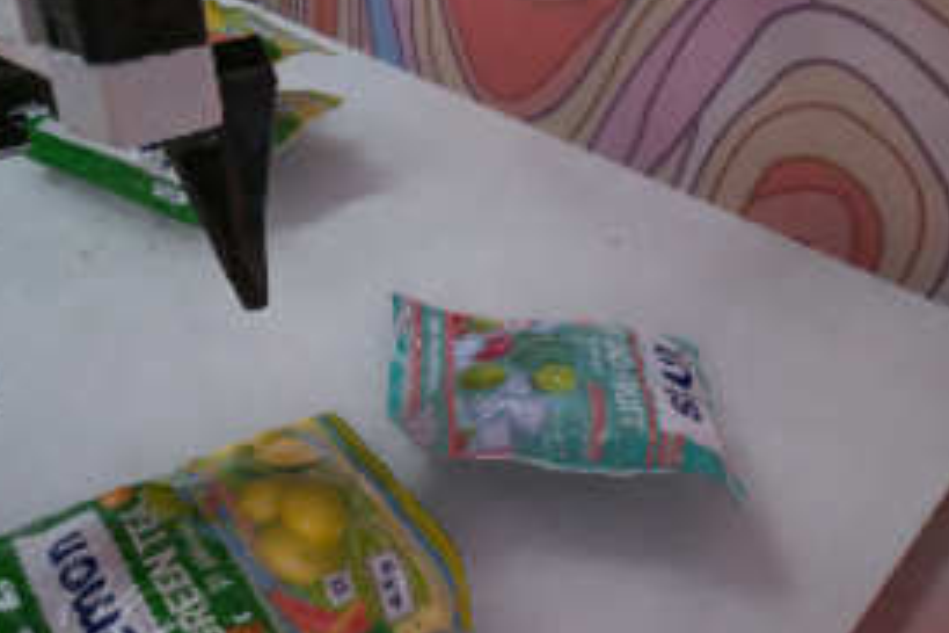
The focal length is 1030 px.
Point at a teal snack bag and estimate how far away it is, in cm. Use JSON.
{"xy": [495, 412], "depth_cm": 40.8}
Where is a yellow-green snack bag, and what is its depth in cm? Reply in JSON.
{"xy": [147, 624], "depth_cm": 32.3}
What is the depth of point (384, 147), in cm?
64.7
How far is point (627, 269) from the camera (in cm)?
56.9
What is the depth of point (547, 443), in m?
0.400
